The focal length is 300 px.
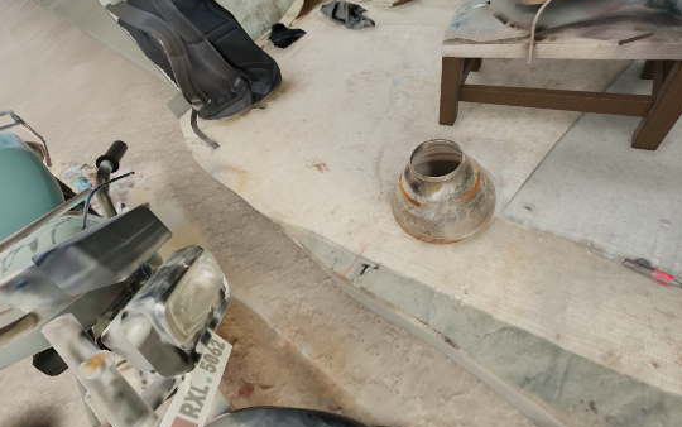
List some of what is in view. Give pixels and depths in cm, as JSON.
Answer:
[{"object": "black backpack", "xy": [234, 85], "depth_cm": 106.3}, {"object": "small weathered metal pot", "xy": [424, 207], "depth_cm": 67.7}, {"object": "low wooden bench", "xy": [677, 77], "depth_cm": 56.3}, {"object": "dark gray cloth", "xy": [332, 9], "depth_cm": 133.4}]

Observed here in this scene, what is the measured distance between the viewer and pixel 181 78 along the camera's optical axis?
3.324ft

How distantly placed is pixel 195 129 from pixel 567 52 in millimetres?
1187

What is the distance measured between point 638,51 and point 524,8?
22.5 cm

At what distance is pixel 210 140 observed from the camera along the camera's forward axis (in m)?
1.17

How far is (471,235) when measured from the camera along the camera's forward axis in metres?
0.71

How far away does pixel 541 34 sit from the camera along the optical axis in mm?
628

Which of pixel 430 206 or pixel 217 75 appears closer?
pixel 430 206

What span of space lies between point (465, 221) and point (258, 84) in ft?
2.90

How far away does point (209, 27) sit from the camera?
1.03m

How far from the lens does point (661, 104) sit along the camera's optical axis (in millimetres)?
612

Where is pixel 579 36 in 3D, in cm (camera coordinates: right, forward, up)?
(47.5, 59.5, 35.7)

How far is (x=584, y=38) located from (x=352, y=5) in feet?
3.36

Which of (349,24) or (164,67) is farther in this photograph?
(349,24)

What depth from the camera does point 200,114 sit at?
1161 mm

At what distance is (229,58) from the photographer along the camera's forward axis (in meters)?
1.04

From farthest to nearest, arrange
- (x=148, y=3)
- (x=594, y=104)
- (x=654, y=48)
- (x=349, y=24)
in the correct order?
(x=349, y=24) → (x=148, y=3) → (x=594, y=104) → (x=654, y=48)

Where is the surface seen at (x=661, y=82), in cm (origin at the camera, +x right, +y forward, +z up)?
(68.7, 64.8, 28.3)
